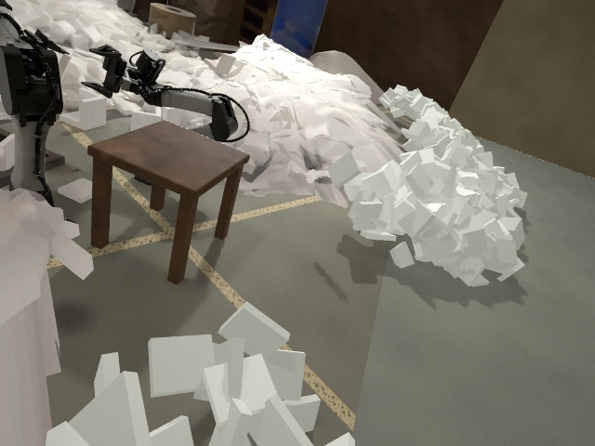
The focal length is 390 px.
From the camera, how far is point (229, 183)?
Looking through the camera, point (229, 183) is about 1.12 metres away.

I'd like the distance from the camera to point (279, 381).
The distance between the lens and point (279, 381) is 0.72 metres.

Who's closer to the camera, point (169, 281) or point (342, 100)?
Of point (342, 100) and point (169, 281), the one nearer the lens is point (169, 281).

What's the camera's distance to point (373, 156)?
The z-distance from the camera to point (373, 156) is 1.73 metres.

